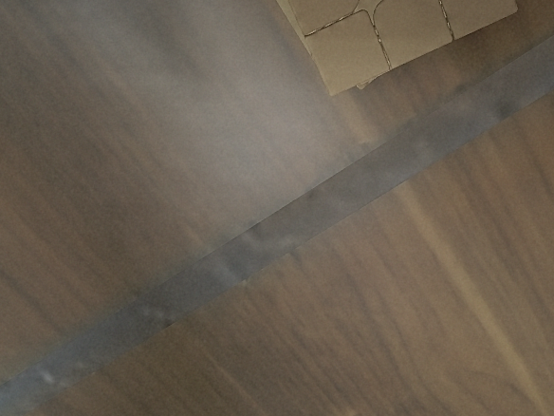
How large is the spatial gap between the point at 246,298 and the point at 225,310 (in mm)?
10

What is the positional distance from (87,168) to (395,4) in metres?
0.13

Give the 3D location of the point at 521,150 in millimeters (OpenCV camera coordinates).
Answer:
(94, -22, 230)

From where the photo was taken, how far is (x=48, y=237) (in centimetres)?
24.2

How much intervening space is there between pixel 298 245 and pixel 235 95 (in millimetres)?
66

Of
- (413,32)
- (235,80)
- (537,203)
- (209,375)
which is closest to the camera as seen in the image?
(413,32)

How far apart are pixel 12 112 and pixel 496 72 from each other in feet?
0.58

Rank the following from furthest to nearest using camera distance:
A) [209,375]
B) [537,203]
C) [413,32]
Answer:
[209,375] > [537,203] > [413,32]

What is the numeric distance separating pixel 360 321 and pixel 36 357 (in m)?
0.14

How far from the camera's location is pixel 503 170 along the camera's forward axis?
0.23m

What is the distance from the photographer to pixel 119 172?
0.23 m

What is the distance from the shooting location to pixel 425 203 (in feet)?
0.78

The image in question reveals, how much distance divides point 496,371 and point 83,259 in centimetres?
18.7

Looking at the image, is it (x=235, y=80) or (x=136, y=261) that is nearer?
(x=235, y=80)

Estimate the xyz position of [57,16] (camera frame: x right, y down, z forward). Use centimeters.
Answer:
(-7.6, -6.6, 20.8)

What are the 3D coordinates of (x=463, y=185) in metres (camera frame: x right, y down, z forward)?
(0.073, -0.009, 0.236)

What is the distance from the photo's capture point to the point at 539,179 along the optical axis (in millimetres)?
235

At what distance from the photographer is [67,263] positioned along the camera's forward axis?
0.25 meters

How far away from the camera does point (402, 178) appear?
0.23 meters

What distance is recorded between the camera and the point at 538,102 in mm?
223

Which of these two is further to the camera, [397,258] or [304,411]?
[304,411]

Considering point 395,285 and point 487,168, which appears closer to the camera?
point 487,168

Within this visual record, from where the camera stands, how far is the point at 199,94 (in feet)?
0.72
